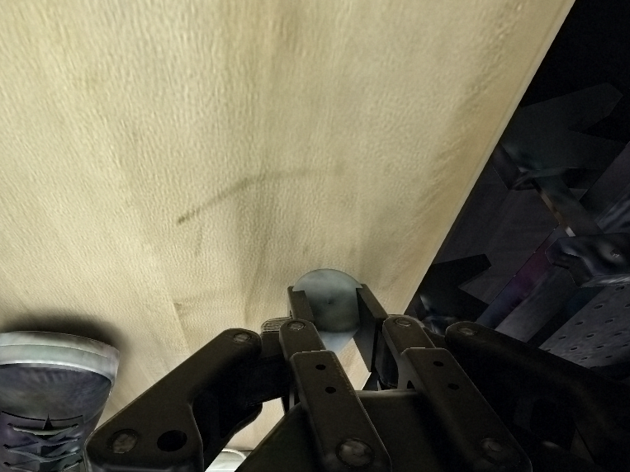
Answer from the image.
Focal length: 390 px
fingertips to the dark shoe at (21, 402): 7.7 in.
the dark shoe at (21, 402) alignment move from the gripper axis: Left by 6.8 in, down by 3.2 in.
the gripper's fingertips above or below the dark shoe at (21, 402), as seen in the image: Above.
